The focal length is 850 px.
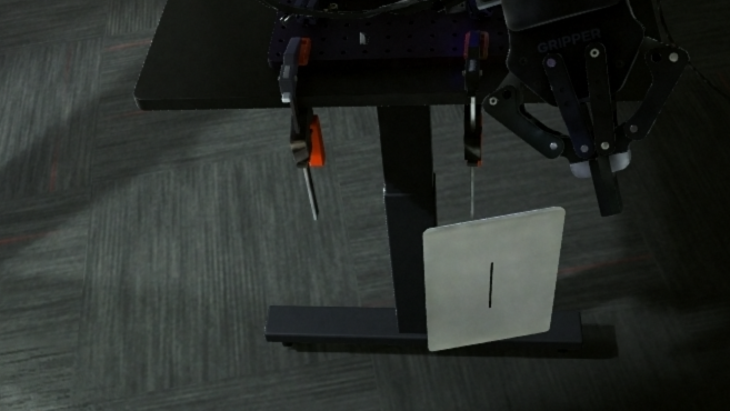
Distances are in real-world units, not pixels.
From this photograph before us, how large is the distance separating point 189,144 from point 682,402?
1.279 m

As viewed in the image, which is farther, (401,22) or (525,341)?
(525,341)

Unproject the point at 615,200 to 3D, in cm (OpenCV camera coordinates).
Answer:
(15.5, -0.3, 53.9)

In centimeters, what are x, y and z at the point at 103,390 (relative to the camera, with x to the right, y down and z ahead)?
(-52.9, 37.5, 171.6)

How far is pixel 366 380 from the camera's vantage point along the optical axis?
1.680 meters

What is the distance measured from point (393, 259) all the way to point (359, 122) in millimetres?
766

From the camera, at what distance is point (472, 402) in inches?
64.18

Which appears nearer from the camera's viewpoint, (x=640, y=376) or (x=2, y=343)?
(x=640, y=376)

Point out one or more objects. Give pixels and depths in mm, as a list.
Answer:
- white square plate (490, 299): 518 mm

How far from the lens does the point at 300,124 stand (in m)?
0.979

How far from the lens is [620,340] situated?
1.689m

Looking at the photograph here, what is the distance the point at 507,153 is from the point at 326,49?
1122mm

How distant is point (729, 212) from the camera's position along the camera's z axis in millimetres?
1866

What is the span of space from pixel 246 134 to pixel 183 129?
0.173 meters

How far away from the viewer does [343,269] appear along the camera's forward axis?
1860 millimetres

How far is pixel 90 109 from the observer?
2290 mm

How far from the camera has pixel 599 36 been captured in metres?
0.525

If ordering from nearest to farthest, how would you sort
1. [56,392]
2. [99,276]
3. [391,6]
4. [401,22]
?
[391,6], [401,22], [56,392], [99,276]
